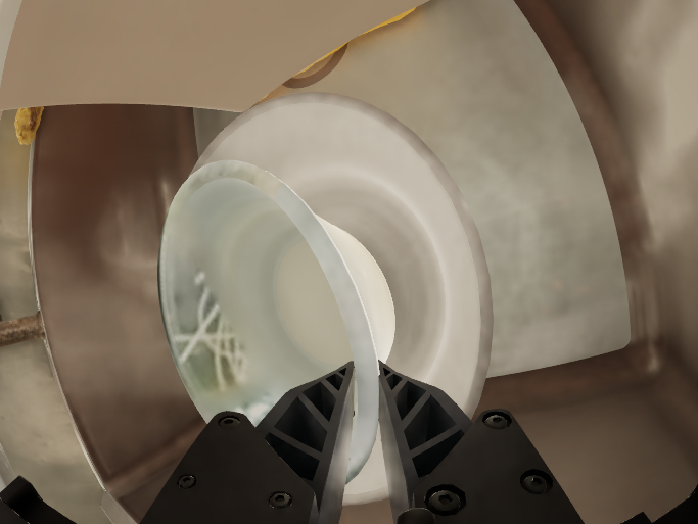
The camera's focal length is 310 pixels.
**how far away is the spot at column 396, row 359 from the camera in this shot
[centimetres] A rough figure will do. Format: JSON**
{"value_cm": 19}

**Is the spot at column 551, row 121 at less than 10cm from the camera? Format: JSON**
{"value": false}

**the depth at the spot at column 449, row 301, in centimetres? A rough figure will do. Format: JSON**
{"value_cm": 14}

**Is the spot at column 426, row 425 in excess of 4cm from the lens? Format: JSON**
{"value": true}

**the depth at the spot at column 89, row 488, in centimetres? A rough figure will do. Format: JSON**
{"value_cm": 22}

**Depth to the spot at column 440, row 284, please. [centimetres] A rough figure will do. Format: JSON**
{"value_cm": 17}

